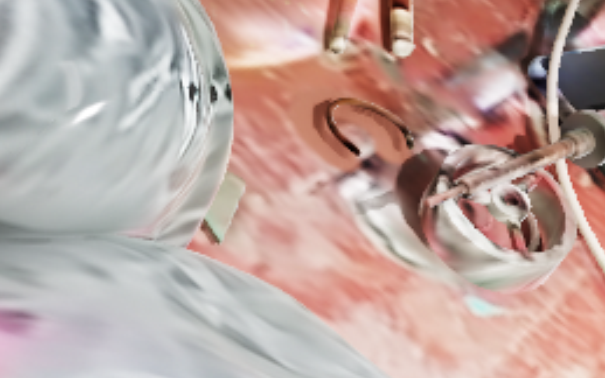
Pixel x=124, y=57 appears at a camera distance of 29 centimeters.
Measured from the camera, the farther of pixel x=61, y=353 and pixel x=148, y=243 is pixel x=148, y=243.
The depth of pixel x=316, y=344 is 32 centimeters.
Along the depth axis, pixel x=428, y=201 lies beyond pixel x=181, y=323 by 14 centimeters.
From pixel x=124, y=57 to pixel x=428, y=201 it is 16 centimeters.
